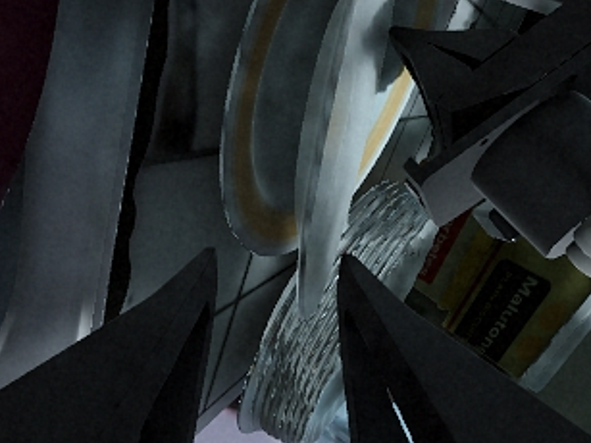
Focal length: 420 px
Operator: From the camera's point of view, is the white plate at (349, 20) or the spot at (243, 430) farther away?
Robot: The spot at (243, 430)
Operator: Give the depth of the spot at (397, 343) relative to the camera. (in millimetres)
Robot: About 71 mm
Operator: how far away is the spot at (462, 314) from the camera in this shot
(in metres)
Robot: About 0.575 m
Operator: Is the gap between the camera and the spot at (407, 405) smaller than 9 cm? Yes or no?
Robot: Yes
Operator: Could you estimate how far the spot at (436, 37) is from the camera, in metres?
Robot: About 0.214 m
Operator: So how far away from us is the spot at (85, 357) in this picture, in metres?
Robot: About 0.060 m
